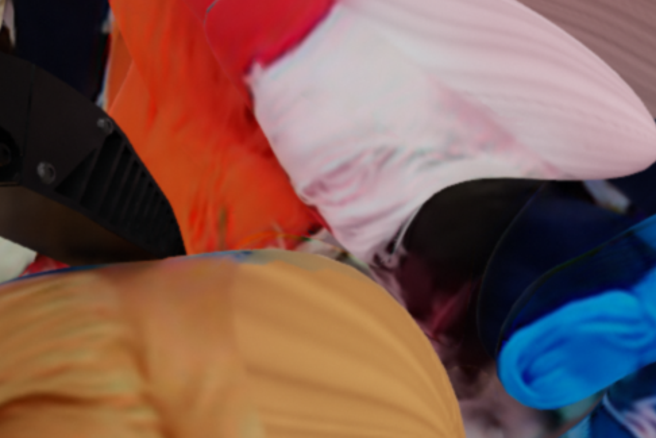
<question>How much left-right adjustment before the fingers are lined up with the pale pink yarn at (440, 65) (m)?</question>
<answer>0.070 m to the right.</answer>
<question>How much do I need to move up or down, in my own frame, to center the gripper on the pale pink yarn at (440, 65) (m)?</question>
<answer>0.142 m up.</answer>
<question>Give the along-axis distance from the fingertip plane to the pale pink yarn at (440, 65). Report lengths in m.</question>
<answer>0.087 m.</answer>
